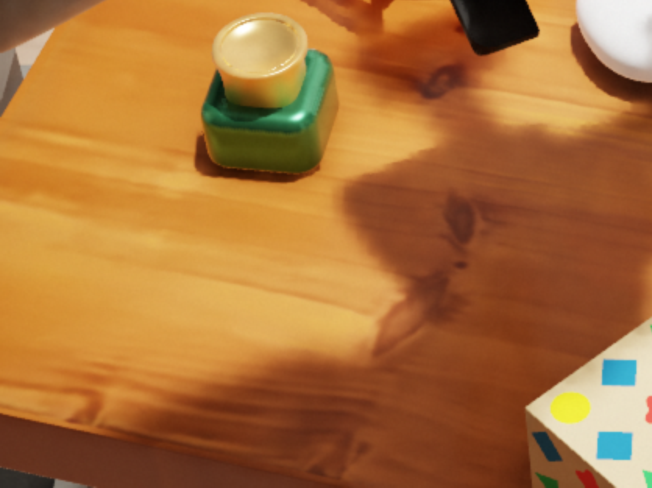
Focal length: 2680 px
Q: Does a 4 inches opening suffice to grasp the green jar seen at <247, 95> across its width? Reply YES or NO.
A: YES.
